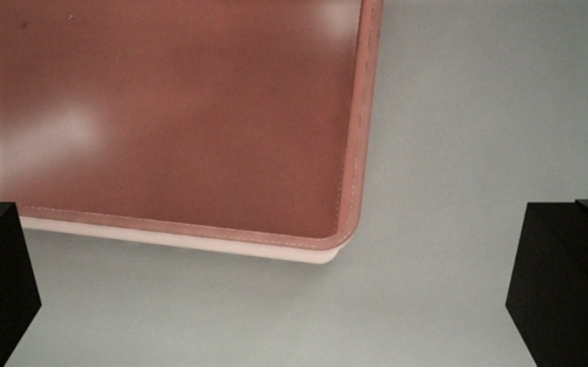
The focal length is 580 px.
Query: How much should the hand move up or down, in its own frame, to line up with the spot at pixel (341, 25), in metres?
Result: 0.018m down
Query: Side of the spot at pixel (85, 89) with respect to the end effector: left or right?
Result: Left
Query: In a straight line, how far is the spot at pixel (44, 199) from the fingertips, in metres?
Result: 0.219m
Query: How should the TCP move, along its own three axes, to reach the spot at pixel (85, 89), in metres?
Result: 0.101m to the left, 0.046m down, 0.202m forward
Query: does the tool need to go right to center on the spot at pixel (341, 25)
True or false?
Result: True
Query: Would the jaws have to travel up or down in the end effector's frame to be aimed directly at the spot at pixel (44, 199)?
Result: Down
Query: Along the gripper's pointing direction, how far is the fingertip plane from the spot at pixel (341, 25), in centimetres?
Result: 21.4cm
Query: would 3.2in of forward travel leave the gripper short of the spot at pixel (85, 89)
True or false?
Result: True
